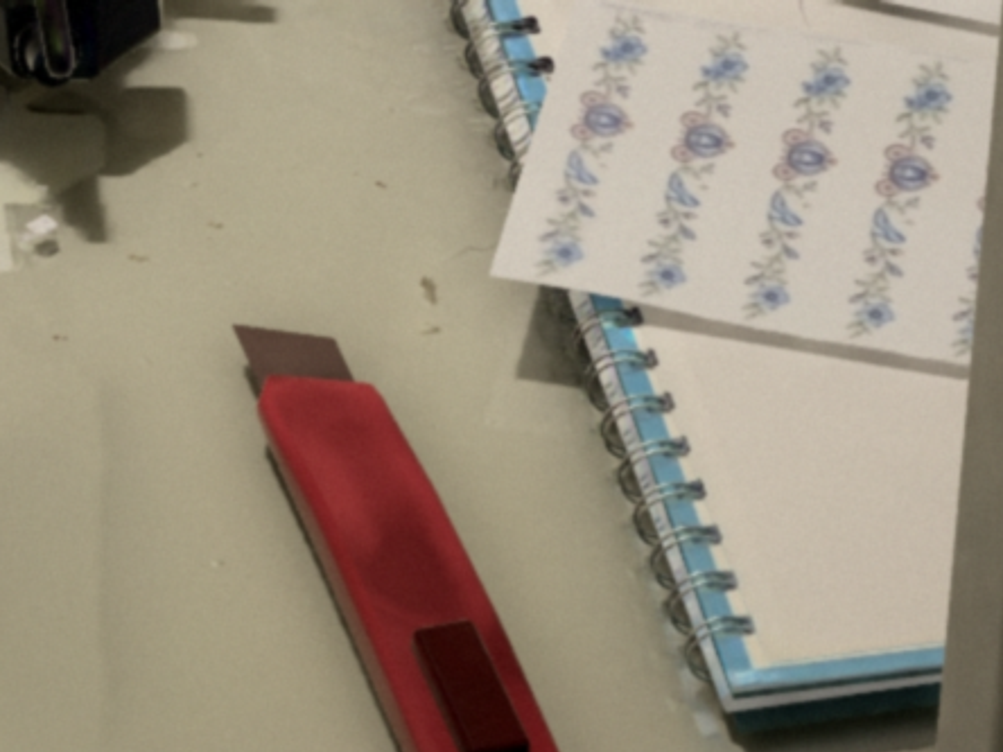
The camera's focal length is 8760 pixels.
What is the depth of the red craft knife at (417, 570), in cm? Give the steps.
Physical size ≈ 2.6 cm
Endpoints: (339, 605), (465, 549)
Apparent size = √((465 - 339)² + (605 - 549)²) = 138 px
Depth = focal length × physical size / apparent size = 8760 × 2.6 / 138 = 165.0 cm
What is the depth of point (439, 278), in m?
1.729
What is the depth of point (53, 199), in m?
1.743
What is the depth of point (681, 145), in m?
1.734
